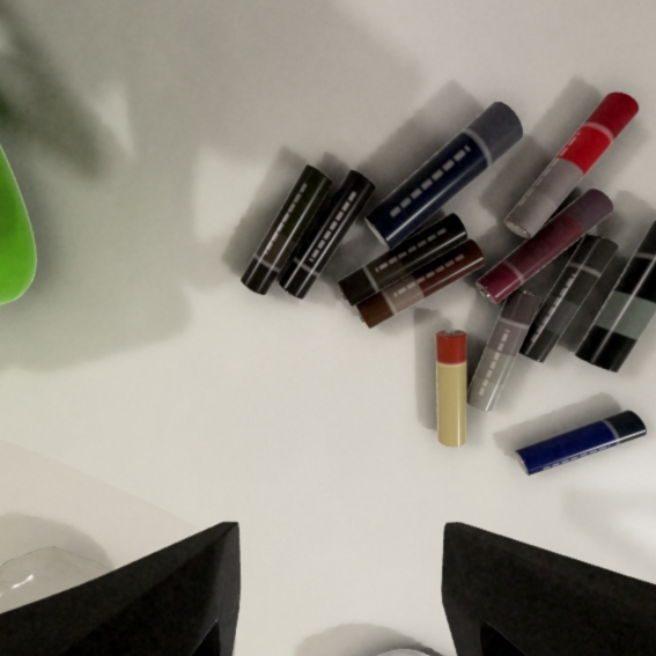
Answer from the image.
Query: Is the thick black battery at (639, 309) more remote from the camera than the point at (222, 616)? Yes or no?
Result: Yes
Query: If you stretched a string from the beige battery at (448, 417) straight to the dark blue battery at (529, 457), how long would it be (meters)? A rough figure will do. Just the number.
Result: 0.04
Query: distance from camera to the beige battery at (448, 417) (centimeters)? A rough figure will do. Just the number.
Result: 14
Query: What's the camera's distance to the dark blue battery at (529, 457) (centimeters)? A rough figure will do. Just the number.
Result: 15
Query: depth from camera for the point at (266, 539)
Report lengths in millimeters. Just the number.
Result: 169
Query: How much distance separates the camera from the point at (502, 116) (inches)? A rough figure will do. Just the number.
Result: 5
